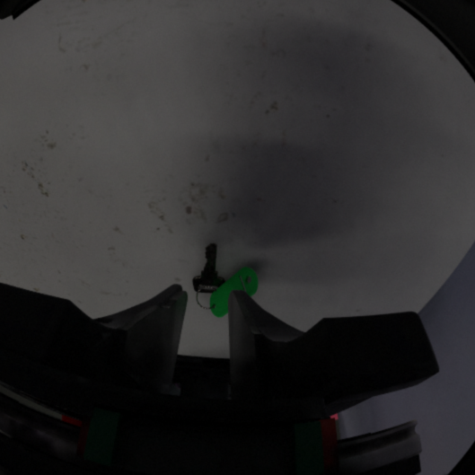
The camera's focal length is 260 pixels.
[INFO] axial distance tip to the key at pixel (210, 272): 33mm
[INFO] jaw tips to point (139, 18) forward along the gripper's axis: 40mm
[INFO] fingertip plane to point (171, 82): 39mm
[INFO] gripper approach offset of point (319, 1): 40mm
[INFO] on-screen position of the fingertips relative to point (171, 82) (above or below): below
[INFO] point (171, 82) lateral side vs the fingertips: left
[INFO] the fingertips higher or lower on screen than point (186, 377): higher
